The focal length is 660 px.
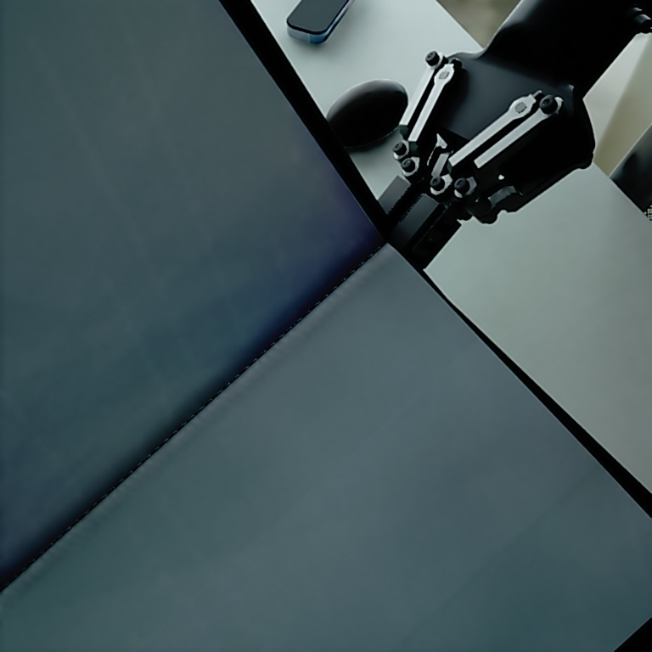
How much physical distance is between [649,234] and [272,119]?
0.421 m

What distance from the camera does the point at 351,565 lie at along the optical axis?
0.274 metres

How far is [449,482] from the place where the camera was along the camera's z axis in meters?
0.274

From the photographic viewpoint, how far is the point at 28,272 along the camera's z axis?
0.232 m

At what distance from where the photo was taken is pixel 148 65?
0.708 ft

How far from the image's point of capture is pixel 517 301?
504 millimetres

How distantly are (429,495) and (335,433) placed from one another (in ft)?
0.153

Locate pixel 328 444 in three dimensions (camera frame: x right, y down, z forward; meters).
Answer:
(0.001, 0.051, 0.281)

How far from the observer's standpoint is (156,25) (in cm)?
21.1

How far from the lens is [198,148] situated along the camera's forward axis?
0.238 metres

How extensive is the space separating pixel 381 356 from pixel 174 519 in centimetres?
11.4

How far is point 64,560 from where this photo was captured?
28.7 centimetres

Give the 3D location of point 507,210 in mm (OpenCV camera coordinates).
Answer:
(81, -51, 293)

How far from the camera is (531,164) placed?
0.910ft

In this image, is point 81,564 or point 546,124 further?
point 81,564

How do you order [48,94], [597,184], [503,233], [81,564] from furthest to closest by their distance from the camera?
[597,184] > [503,233] > [81,564] > [48,94]

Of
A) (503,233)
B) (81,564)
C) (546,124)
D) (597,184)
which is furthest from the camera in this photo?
(597,184)

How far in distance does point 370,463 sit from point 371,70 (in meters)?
0.494

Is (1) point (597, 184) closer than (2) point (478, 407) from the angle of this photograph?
No

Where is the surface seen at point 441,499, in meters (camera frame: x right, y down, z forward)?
(0.048, 0.072, 0.273)

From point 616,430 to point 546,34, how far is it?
28.1 cm

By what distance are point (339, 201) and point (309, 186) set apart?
1.7 centimetres

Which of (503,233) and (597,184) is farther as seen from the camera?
(597,184)
